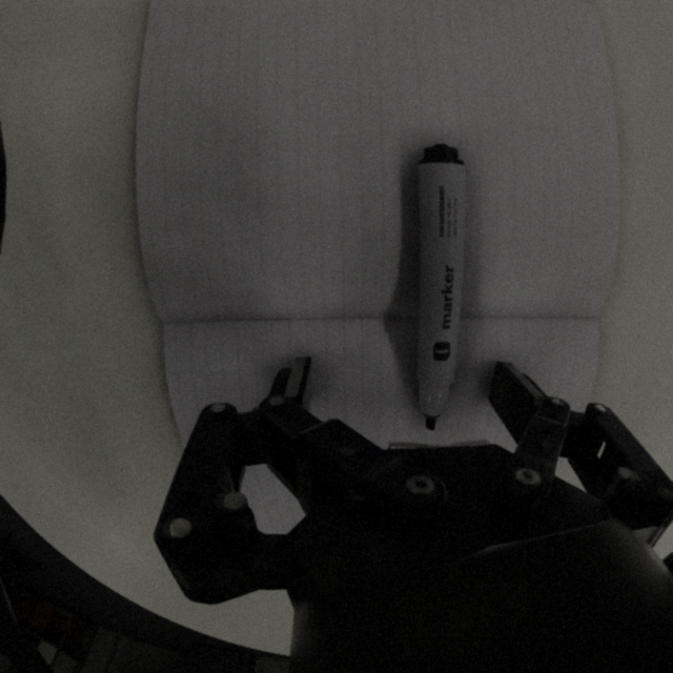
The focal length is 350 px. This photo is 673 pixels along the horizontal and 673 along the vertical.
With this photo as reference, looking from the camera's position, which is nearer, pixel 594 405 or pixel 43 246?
pixel 594 405

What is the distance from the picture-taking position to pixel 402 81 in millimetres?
112

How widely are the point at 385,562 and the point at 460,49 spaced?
175 mm

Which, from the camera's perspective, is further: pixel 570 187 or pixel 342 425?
pixel 570 187

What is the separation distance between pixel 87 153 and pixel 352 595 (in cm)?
20.3

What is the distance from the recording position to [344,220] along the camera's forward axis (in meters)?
0.13

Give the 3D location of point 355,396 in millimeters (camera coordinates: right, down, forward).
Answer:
(9, 27, 158)

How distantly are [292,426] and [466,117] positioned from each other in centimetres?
13.3

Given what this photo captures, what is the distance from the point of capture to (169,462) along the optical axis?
0.19m

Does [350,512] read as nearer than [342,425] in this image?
Yes

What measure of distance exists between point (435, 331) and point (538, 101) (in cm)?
11.5

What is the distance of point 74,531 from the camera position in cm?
23.8

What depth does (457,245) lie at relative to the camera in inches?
4.74

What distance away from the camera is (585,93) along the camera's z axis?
0.11 m

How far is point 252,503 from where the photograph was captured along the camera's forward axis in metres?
0.19

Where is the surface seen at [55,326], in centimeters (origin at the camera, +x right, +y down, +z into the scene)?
(-16.7, -0.6, 16.1)

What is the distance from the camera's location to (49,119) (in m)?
0.12
